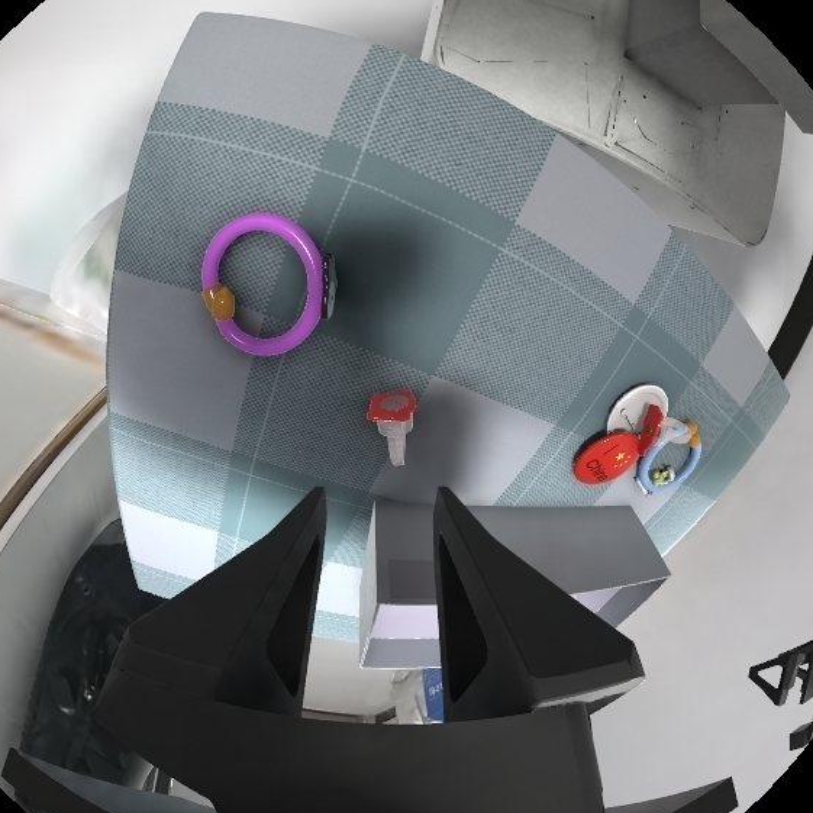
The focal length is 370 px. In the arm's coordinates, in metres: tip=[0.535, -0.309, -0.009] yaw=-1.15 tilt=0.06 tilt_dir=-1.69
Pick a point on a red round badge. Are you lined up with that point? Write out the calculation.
Red round badge: at (612, 448)
Spot straight below the gripper: (377, 418)
Offset right in the picture ~ 0.129 m
Offset up in the picture ~ -0.020 m
Picture right, in the arm's axes = (cos(yaw), sin(yaw)) = (cos(-1.15), sin(-1.15)) = (0.408, -0.913)
Picture up, in the arm's axes = (-sin(yaw), cos(yaw)) = (0.913, 0.408)
Move = offset right * picture right + offset up * picture up = 0.129 * (0.408, -0.913) + (-0.020) * (0.913, 0.408) = (0.034, -0.126) m
New position = tip + move = (0.535, -0.309) + (0.034, -0.126) = (0.569, -0.435) m
Length of the move = sqrt(0.034**2 + (-0.126)**2) = 0.131 m
Lined up (within 0.02 m)? 0.131 >= 0.02, so no
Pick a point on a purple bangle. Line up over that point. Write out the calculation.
Purple bangle: at (325, 271)
Spot straight below the gripper: (377, 418)
Offset right in the picture ~ -0.020 m
Offset up in the picture ~ 0.061 m
Picture right, in the arm's axes = (cos(yaw), sin(yaw)) = (cos(-1.15), sin(-1.15)) = (0.408, -0.913)
Picture up, in the arm's axes = (-sin(yaw), cos(yaw)) = (0.913, 0.408)
Move = offset right * picture right + offset up * picture up = -0.020 * (0.408, -0.913) + 0.061 * (0.913, 0.408) = (0.048, 0.043) m
New position = tip + move = (0.535, -0.309) + (0.048, 0.043) = (0.583, -0.266) m
Length of the move = sqrt(0.048**2 + 0.043**2) = 0.064 m
Already lined up (within 0.02 m)? 0.064 >= 0.02, so no
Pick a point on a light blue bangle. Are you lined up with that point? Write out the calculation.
Light blue bangle: at (644, 481)
Spot straight below the gripper: (377, 418)
Offset right in the picture ~ 0.175 m
Offset up in the picture ~ -0.052 m
Picture right, in the arm's axes = (cos(yaw), sin(yaw)) = (cos(-1.15), sin(-1.15)) = (0.408, -0.913)
Picture up, in the arm's axes = (-sin(yaw), cos(yaw)) = (0.913, 0.408)
Move = offset right * picture right + offset up * picture up = 0.175 * (0.408, -0.913) + (-0.052) * (0.913, 0.408) = (0.024, -0.181) m
New position = tip + move = (0.535, -0.309) + (0.024, -0.181) = (0.559, -0.490) m
Length of the move = sqrt(0.024**2 + (-0.181)**2) = 0.183 m
Lined up (within 0.02 m)? 0.183 >= 0.02, so no
